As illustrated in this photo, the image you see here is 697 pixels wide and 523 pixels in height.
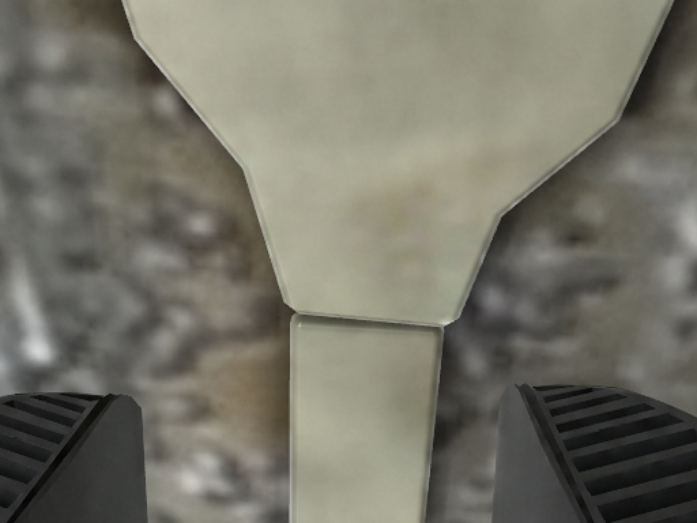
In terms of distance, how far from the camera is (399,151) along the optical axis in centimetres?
9.7

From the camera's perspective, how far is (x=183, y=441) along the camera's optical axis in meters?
0.129

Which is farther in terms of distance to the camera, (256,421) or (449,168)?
(256,421)

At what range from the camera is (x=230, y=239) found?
11.4cm

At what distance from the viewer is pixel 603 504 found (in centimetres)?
6.4

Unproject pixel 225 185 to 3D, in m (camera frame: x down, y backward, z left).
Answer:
(-0.009, -0.111, 0.015)

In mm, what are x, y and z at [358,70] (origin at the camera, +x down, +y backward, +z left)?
(-20, -94, -1)

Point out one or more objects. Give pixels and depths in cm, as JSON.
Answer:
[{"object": "large open-end wrench", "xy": [354, 116], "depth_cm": 9.6}]

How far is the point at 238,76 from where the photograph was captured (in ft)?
0.312

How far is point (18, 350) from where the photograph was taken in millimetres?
124

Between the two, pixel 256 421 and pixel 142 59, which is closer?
pixel 142 59

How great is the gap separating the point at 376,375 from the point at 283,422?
0.81 inches

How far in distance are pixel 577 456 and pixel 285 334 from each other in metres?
0.057

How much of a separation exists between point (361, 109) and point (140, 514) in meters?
0.047

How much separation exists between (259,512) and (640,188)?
7.1 centimetres

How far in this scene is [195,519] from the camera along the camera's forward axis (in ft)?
0.442

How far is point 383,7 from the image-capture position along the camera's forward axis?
0.091 metres
